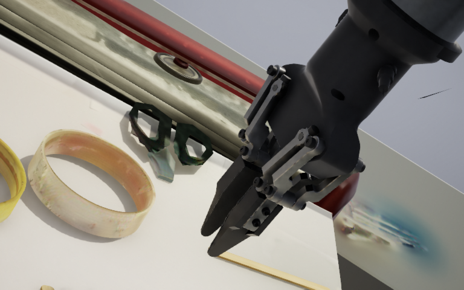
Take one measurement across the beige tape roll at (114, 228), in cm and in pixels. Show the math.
Physical size ≈ 8.8 cm
Opposite edges: (36, 151), (145, 216)
Apparent size = √((145 − 36)² + (216 − 151)²) = 127 px
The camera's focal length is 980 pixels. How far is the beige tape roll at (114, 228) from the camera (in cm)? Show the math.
Distance = focal length × physical size / apparent size = 980 × 8.8 / 127 = 67.9 cm
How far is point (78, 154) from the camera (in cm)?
73.5
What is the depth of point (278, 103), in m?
0.616
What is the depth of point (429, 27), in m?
0.536
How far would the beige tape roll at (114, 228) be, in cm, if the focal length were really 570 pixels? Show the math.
Distance = focal length × physical size / apparent size = 570 × 8.8 / 127 = 39.5 cm
